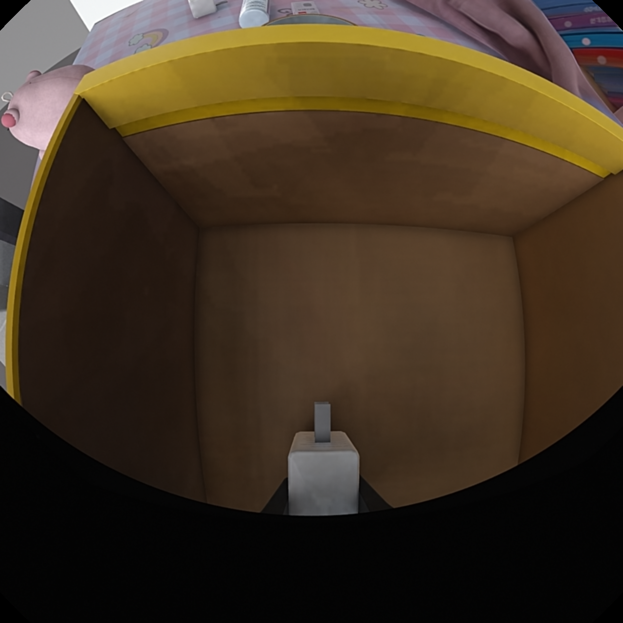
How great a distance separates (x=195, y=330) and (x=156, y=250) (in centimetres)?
5.6

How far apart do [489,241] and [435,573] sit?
0.639 ft

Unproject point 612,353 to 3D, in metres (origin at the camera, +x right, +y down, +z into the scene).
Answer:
(0.140, 0.019, 0.081)

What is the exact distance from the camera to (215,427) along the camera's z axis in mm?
147

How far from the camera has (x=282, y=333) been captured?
15.3cm

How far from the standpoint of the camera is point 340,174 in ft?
0.363

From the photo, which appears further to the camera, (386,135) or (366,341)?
(366,341)

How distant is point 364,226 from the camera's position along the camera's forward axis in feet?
0.527

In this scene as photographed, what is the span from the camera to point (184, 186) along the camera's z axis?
4.48 inches

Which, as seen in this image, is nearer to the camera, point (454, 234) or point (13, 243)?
point (454, 234)

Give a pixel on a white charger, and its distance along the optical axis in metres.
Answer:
[327, 481], 0.092 metres

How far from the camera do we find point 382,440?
0.480 feet

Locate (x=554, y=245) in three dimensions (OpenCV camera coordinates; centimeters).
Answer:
(13.9, -3.8, 12.1)

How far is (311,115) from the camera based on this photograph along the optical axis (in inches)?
3.02

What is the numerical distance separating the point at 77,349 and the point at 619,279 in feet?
0.678

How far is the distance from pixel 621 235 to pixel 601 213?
1.6 cm

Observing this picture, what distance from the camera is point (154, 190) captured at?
0.339 ft
